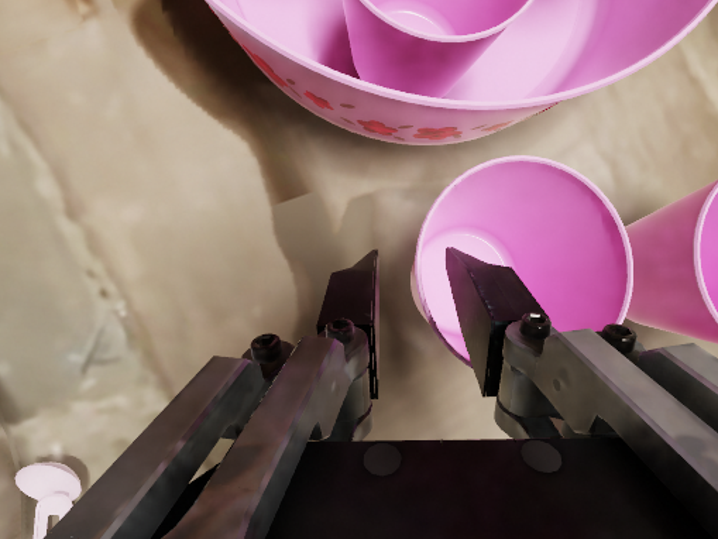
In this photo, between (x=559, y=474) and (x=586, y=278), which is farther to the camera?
(x=586, y=278)

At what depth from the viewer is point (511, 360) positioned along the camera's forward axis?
6.7 cm

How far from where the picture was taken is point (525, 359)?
0.065 metres

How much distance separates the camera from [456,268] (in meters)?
0.112

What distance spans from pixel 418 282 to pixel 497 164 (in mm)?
52

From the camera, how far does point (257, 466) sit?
0.126 feet

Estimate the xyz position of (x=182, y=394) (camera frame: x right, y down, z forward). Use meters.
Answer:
(-0.023, 0.016, 0.049)

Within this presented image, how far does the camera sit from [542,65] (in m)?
0.210

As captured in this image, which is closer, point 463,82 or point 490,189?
point 490,189

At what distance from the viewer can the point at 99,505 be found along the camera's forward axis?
36 millimetres

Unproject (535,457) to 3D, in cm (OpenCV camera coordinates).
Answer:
(2.1, 2.3, 4.3)

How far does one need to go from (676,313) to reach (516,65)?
0.492 feet

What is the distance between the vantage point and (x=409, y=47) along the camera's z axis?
140mm

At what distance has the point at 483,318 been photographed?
0.081 m

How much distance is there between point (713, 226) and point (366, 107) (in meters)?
0.186

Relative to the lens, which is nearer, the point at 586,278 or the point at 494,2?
the point at 586,278

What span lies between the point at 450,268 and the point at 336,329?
0.065 m
